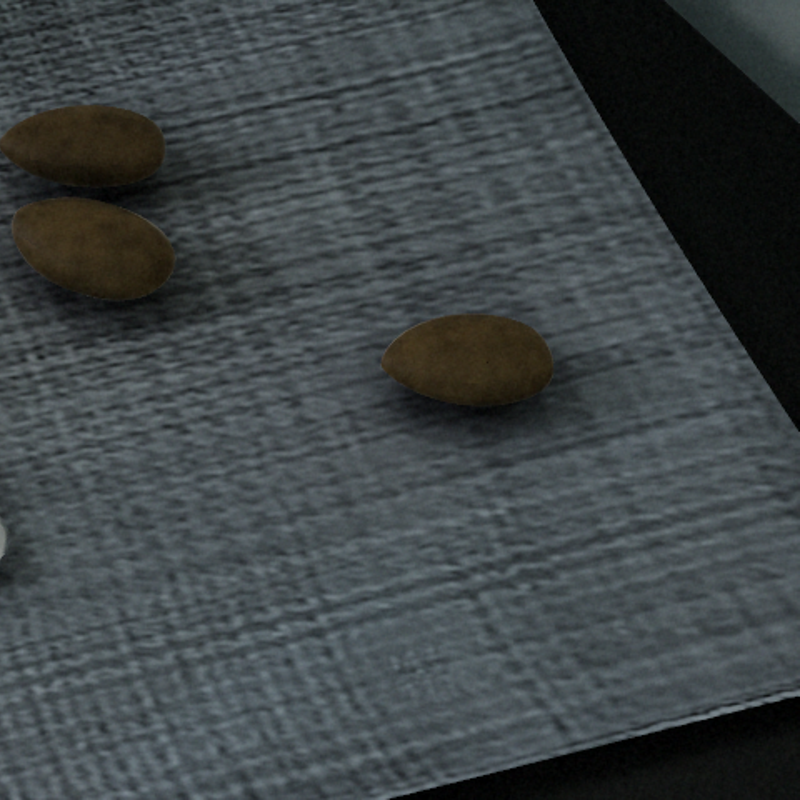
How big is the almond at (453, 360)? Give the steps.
Actual size ≈ 1.9 cm
Edge pixels: (382, 360), (552, 360)
Apparent size = 552 - 382 = 170 px
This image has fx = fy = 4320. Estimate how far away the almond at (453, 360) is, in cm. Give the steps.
Depth = focal length × actual size / apparent size = 4320 × 1.9 / 170 = 48.3 cm
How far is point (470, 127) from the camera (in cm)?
51.8
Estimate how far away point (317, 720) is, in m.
0.439
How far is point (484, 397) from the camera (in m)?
0.471
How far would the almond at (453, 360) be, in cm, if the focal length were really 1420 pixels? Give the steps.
Depth = focal length × actual size / apparent size = 1420 × 1.9 / 170 = 15.9 cm
